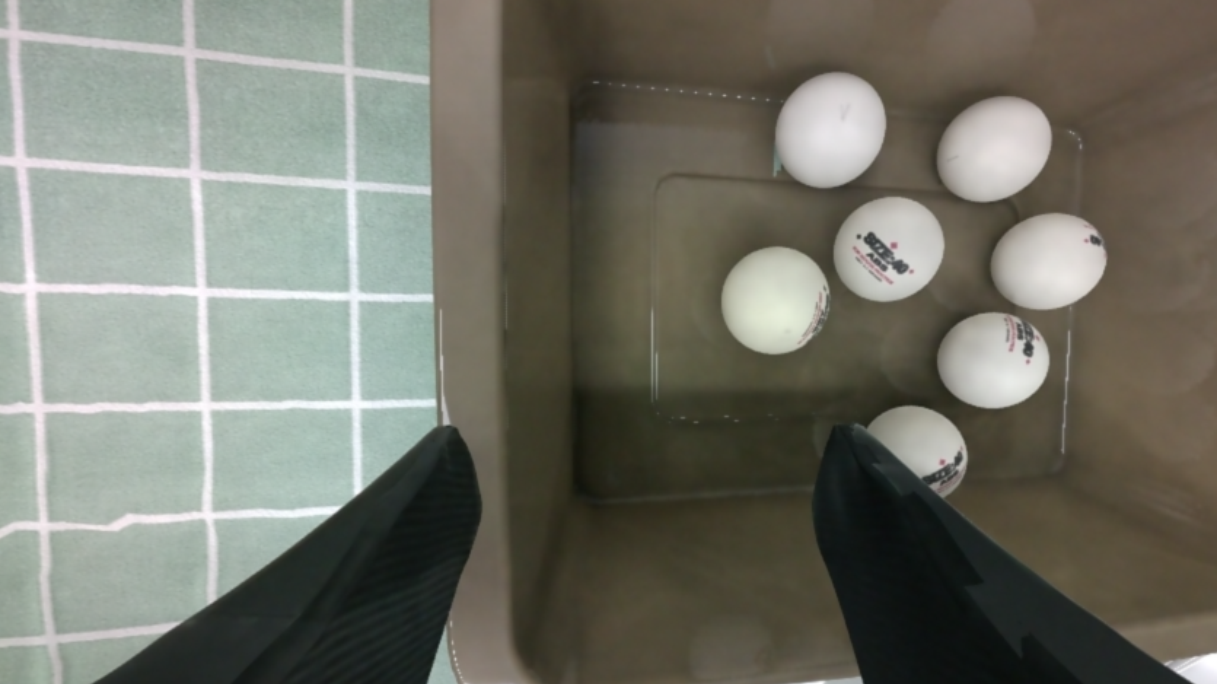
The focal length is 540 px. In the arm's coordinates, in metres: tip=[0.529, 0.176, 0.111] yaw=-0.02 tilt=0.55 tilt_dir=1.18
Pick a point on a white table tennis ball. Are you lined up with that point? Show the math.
White table tennis ball: pixel (830, 117)
Spot straight below the gripper: (592, 390)
Error right in the image ≈ 0.079 m
Error up in the image ≈ 0.098 m
Image right, in the arm's axes = (cos(yaw), sin(yaw)) = (cos(-0.02), sin(-0.02)) = (1.000, -0.020)
Image up, in the arm's axes = (-sin(yaw), cos(yaw)) = (0.020, 1.000)
Move = error right * image right + error up * image up = 0.079 * (1.000, -0.020) + 0.098 * (0.020, 1.000) = (0.081, 0.096) m
Target = tip + move = (0.529, 0.176) + (0.081, 0.096) = (0.610, 0.272) m
Length of the move = sqrt(0.081^2 + 0.096^2) = 0.126 m
Lined up (within 0.02 m)? 0.126 >= 0.02, so no
